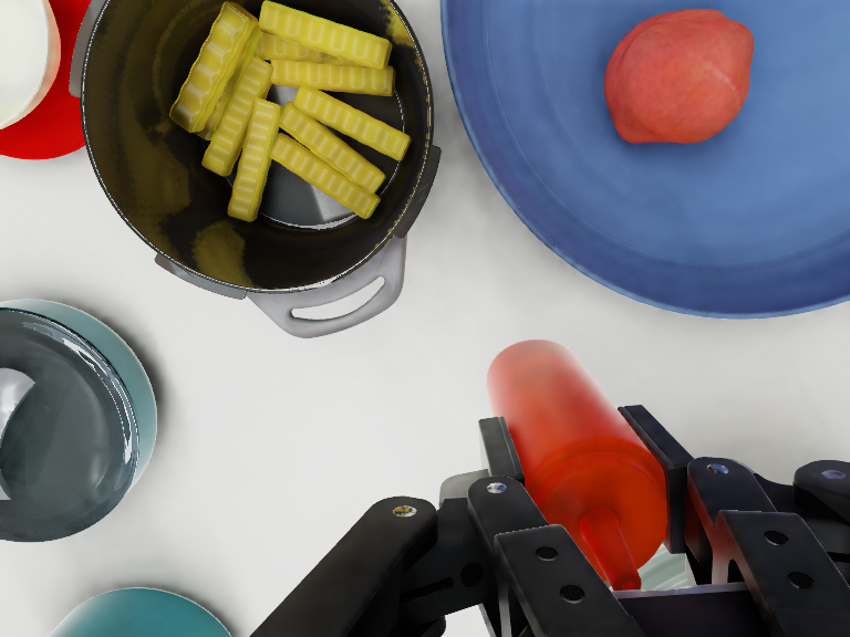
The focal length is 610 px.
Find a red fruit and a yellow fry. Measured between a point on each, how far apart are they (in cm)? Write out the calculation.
Red fruit: pixel (707, 81), depth ~ 21.5 cm
Yellow fry: pixel (218, 54), depth ~ 23.3 cm
Gap in the image plane ~ 17.9 cm
Depth gap = 23.3 - 21.5 = 1.8 cm
Distance = sqrt(gap in the image plane**2 + depth gap**2) = sqrt(17.9**2 + 1.8**2) = 18.0 cm
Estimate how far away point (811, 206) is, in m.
0.272
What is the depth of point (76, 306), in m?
0.296
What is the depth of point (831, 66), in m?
0.259
